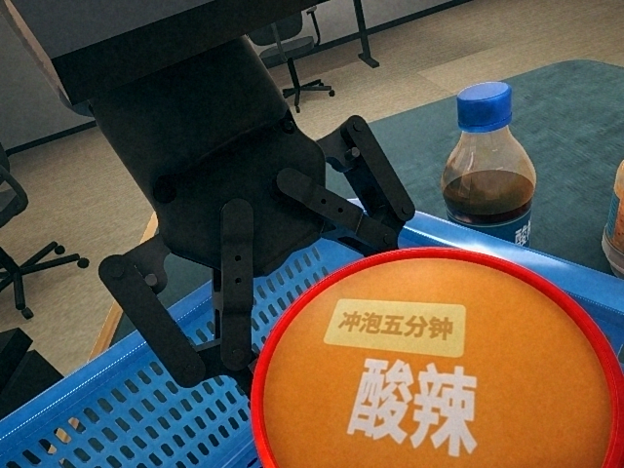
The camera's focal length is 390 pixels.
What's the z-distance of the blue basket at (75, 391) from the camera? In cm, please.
The blue basket at (75, 391) is at a depth of 21 cm.
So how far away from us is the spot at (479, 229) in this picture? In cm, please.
The distance between the camera and the spot at (479, 229) comes out to 26 cm.
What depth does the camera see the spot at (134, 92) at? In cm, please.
Along the camera's viewing axis, the spot at (134, 92) is 14 cm out.
